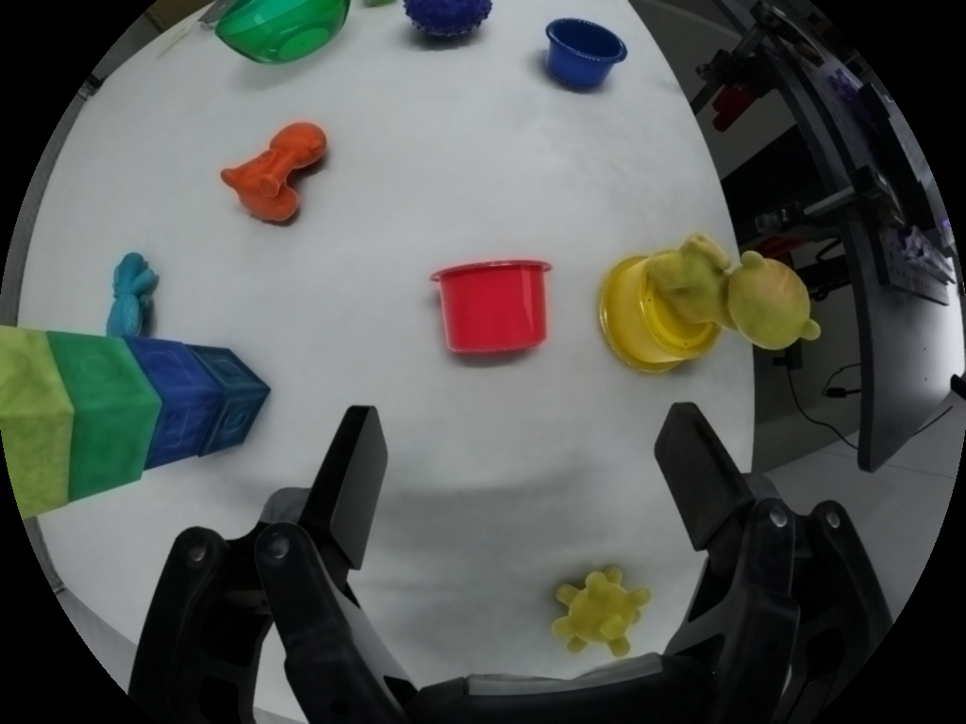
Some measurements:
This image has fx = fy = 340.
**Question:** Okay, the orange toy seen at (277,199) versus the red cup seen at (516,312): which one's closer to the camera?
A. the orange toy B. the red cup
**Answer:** B.

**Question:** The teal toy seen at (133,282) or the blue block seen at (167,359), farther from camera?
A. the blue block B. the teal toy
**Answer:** B.

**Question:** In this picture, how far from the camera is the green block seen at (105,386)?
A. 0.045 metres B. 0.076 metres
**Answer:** B.

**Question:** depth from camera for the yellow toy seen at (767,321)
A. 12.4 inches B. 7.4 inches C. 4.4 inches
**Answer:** C.

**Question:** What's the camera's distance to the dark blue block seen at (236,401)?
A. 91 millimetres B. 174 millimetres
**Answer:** B.

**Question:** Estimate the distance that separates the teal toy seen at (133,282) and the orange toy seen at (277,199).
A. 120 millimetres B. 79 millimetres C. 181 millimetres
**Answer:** C.

